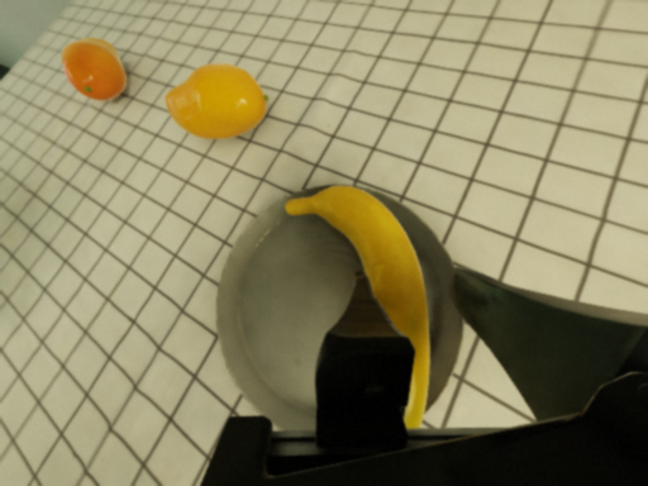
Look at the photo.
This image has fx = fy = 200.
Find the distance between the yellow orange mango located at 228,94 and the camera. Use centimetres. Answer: 19.1
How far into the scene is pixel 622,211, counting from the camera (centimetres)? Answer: 15.1
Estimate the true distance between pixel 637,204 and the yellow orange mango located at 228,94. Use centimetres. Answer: 35.5
